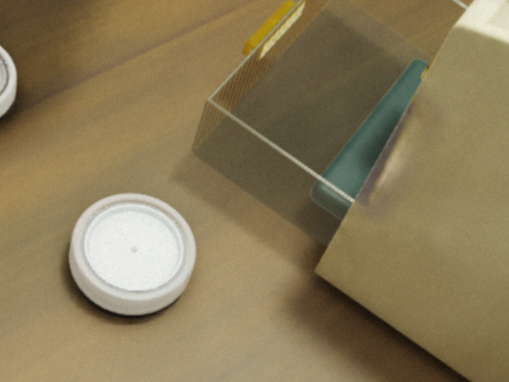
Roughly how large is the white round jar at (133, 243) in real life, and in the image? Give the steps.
Real size ≈ 7.5 cm
Endpoints: (121, 318), (142, 194)
Size in pixels = √((142 - 121)² + (318 - 194)²) = 126 px
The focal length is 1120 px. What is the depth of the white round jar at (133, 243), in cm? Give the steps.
Distance = focal length × real size / size in pixels = 1120 × 7.5 / 126 = 66.7 cm
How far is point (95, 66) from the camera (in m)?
0.727
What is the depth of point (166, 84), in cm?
73.7
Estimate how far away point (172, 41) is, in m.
0.754
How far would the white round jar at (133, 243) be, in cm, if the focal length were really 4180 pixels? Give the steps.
Distance = focal length × real size / size in pixels = 4180 × 7.5 / 126 = 248.8 cm
